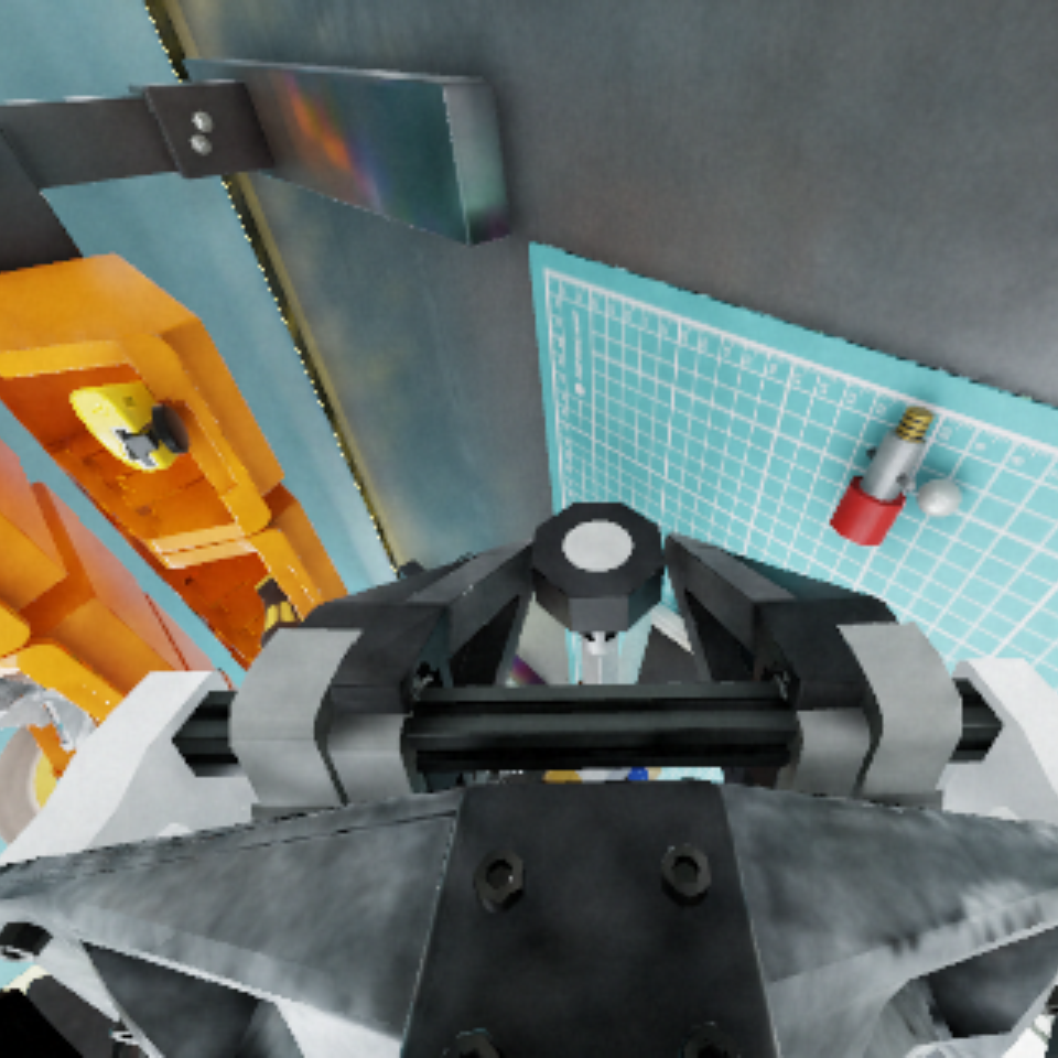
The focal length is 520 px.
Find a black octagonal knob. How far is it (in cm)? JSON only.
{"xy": [596, 590], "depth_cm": 14.0}
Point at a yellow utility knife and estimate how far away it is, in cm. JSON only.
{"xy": [130, 401], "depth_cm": 20.5}
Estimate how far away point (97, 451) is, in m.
0.308
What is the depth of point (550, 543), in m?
0.153
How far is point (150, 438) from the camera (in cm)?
20.4
